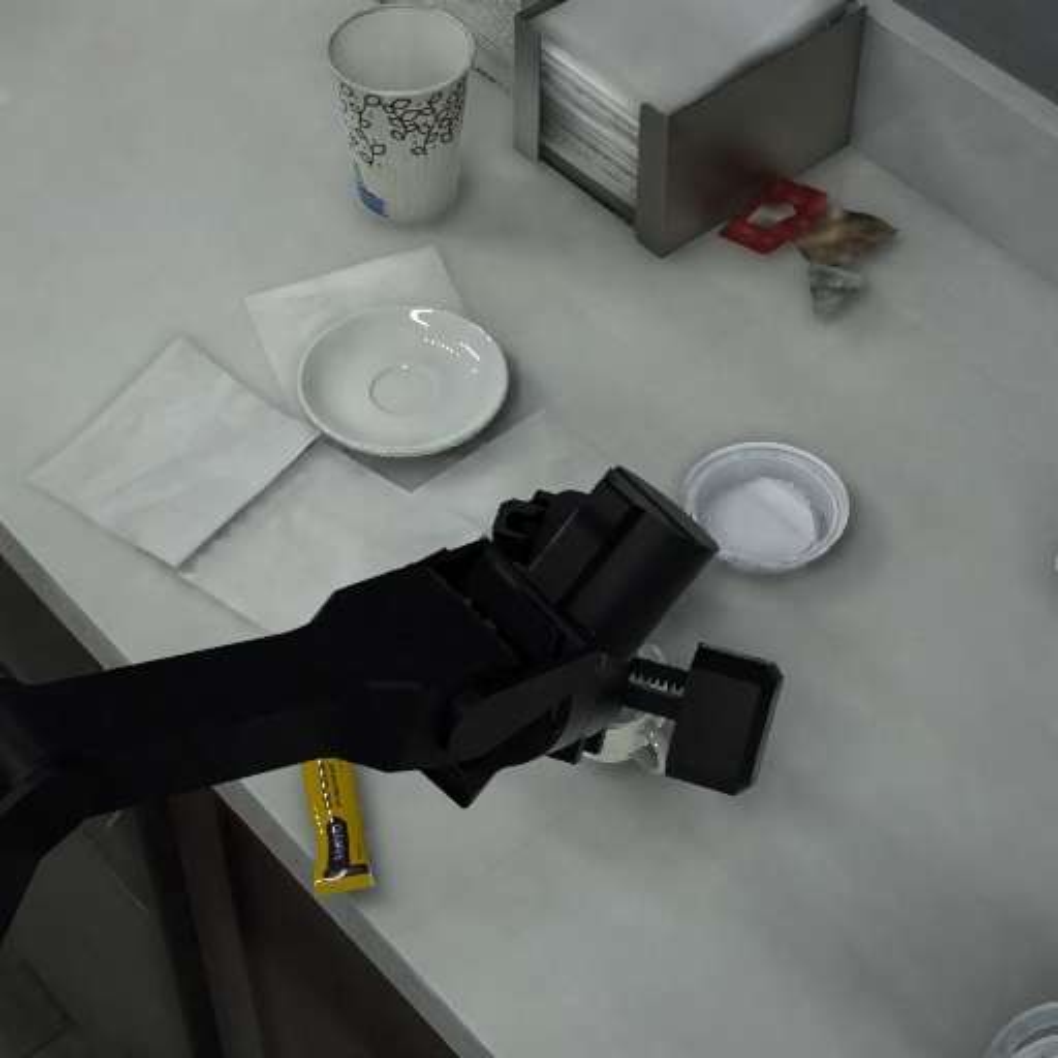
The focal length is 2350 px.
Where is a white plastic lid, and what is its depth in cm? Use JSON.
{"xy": [761, 521], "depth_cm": 129.2}
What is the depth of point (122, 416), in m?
1.343
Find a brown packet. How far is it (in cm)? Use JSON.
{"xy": [821, 246], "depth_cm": 143.8}
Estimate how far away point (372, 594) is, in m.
0.915
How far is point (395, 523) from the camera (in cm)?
129.2
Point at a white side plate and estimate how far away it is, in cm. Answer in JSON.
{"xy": [449, 375], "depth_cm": 136.2}
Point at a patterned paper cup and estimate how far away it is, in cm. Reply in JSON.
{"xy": [399, 156], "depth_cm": 141.0}
